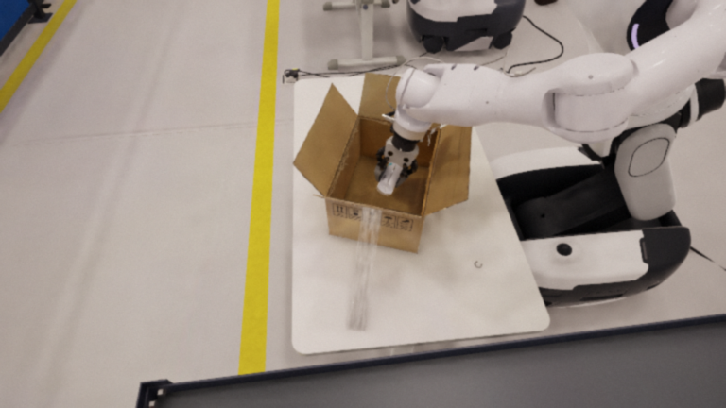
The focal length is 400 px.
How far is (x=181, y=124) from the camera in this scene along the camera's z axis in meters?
2.263

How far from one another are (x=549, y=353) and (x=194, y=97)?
244.6 cm

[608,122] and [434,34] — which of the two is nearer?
[608,122]

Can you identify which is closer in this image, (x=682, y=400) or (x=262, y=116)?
(x=682, y=400)

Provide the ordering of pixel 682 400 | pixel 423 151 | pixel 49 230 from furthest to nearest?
pixel 49 230 → pixel 423 151 → pixel 682 400

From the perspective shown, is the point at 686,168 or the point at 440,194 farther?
the point at 686,168

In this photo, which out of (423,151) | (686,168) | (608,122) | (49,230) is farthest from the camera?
(686,168)

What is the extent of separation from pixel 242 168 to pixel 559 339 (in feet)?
6.038

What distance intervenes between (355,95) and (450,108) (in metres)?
0.748

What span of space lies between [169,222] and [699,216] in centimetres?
245.8

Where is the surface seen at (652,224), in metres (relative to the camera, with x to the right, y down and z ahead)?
(1.128, 0.079, 1.554)

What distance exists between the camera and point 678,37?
0.593 metres

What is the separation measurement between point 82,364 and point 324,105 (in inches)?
52.77

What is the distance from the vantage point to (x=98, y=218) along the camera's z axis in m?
1.866

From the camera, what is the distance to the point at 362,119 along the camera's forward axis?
1109 mm

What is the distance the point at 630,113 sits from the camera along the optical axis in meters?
0.582

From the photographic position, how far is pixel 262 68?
2.586 m

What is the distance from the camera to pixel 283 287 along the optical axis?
1649 mm

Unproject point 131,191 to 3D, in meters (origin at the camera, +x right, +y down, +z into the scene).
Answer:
(-1.138, -0.063, 1.966)

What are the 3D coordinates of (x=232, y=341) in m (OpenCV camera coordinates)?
(-0.497, 0.522, 1.515)

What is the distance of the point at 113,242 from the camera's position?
1.787 metres

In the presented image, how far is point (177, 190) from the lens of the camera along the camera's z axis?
6.457 ft

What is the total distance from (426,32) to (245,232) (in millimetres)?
1703
